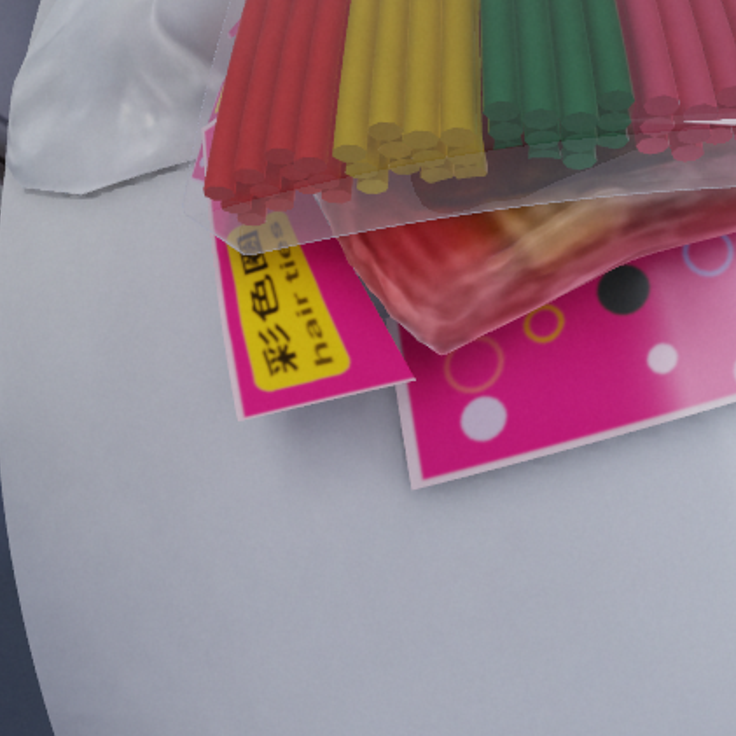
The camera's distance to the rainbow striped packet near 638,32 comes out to 5.4 cm.
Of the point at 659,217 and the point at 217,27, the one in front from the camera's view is the point at 659,217.
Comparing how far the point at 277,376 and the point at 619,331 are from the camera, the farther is the point at 619,331.
